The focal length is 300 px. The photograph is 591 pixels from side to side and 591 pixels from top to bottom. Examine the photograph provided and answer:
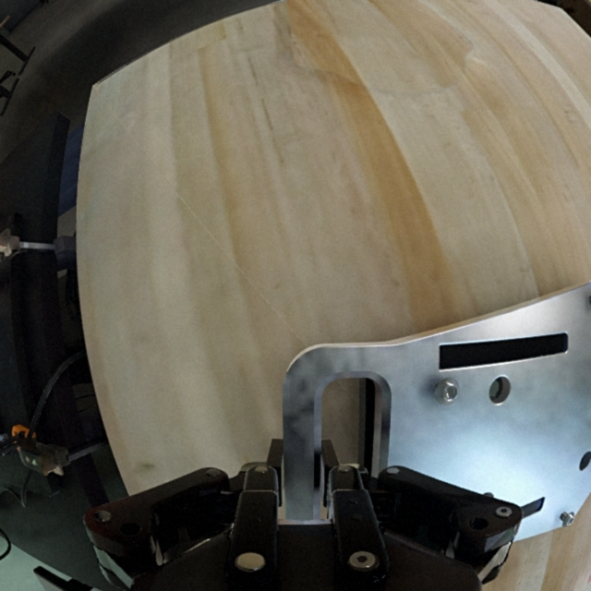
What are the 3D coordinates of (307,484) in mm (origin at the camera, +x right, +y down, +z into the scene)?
(5, 89, 121)

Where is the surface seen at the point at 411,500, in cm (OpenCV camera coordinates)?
(4.5, 7.9, 9.0)

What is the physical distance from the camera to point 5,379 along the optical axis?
190 millimetres

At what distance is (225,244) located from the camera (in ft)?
0.657

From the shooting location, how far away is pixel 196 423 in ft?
0.625

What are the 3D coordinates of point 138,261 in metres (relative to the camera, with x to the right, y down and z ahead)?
(-0.124, -0.027, 0.211)

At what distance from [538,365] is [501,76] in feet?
0.862

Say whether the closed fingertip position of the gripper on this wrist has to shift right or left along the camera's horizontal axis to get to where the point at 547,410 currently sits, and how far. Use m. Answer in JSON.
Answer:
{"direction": "right", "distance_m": 0.144}

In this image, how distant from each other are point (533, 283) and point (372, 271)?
12.1cm

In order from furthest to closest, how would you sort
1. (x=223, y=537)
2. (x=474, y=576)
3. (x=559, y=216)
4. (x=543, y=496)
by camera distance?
(x=559, y=216) → (x=543, y=496) → (x=223, y=537) → (x=474, y=576)

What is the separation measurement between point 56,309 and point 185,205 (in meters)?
0.170

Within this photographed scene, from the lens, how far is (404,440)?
4.81 inches

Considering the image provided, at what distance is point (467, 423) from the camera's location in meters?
0.122

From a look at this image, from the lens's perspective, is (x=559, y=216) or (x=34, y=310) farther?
(x=34, y=310)

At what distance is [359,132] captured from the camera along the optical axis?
0.194m

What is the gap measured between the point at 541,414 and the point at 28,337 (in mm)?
413

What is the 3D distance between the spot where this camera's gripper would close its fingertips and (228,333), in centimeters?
9.1

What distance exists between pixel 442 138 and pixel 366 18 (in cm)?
17.4

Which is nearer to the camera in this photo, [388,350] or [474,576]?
[474,576]

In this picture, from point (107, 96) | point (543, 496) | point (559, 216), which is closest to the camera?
point (543, 496)

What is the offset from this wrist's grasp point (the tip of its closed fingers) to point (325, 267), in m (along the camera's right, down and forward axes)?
(0.016, -0.105, 0.043)

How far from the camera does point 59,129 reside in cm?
24.6

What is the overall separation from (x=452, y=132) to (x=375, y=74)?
8.4cm

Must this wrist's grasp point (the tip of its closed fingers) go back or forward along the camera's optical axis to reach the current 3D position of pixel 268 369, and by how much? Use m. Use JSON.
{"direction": "forward", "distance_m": 0.042}

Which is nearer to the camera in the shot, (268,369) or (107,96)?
(268,369)

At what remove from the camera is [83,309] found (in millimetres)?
218

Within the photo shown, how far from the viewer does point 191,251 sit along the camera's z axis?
20.4cm
